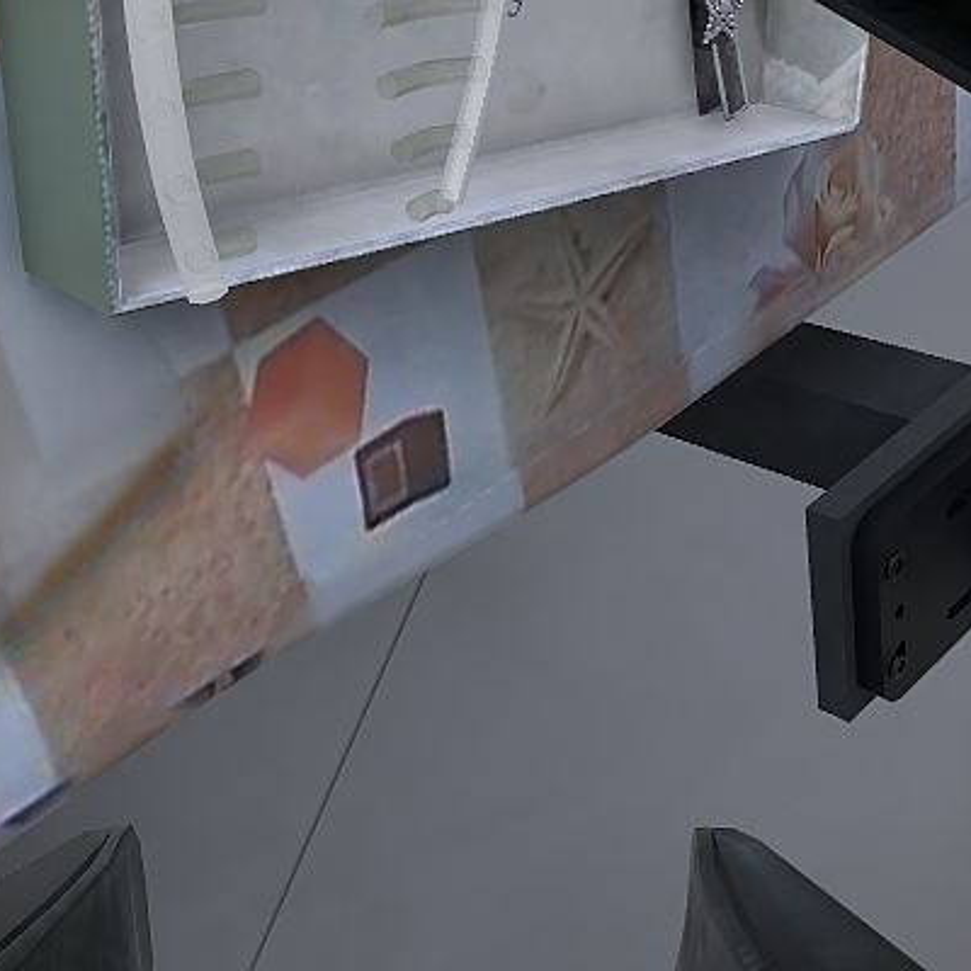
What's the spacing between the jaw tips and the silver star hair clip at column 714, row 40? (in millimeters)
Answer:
306
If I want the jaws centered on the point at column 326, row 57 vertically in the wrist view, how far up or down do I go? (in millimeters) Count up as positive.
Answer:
27
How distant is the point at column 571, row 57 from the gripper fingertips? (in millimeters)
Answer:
277
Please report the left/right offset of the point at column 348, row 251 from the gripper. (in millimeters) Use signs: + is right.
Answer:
-20
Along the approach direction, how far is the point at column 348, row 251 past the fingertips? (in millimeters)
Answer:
194
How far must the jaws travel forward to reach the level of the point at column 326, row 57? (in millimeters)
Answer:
223
